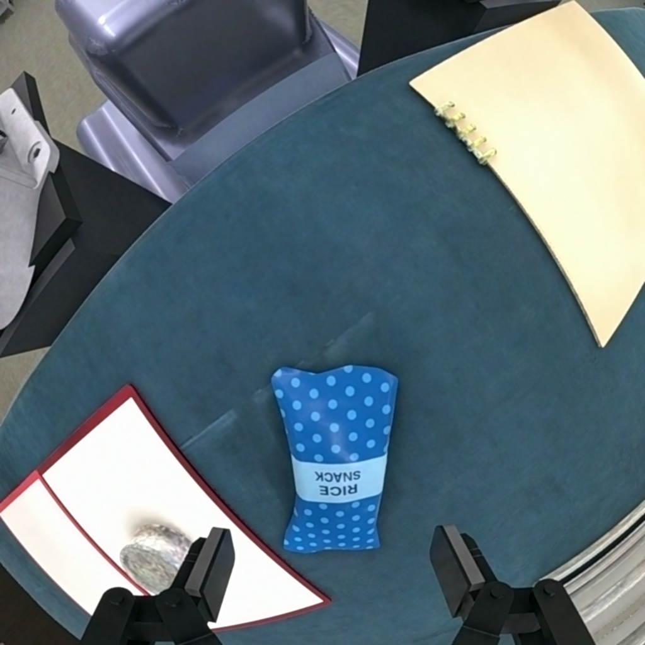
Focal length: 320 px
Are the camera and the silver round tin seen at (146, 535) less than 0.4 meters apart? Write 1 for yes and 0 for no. 1
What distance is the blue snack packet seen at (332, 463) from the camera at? Approximately 0.150 meters.
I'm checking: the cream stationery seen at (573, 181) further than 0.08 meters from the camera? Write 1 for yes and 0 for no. 1
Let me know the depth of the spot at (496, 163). Approximately 0.149 meters.
